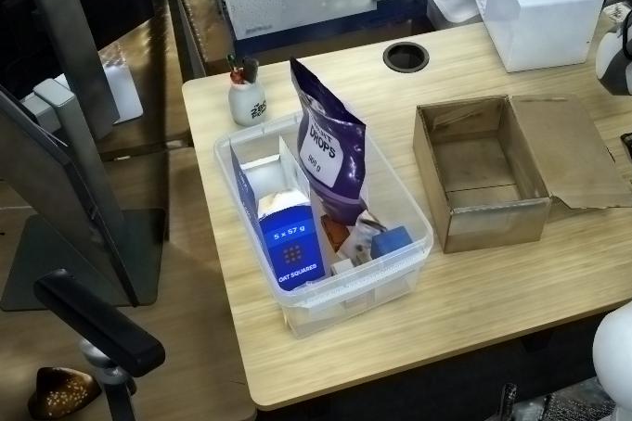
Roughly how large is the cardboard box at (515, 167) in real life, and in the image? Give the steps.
Actual size ≈ 30.8 cm
Endpoints: (422, 181), (610, 153)
Apparent size = √((610 - 422)² + (181 - 153)²) = 190 px
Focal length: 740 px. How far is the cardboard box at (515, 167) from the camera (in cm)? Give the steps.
Depth = focal length · actual size / apparent size = 740 · 30.8 / 190 = 120.0 cm
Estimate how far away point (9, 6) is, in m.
1.262
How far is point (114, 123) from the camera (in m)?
1.491
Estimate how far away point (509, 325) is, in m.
1.094
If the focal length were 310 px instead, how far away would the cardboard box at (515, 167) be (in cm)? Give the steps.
Depth = focal length · actual size / apparent size = 310 · 30.8 / 190 = 50.3 cm
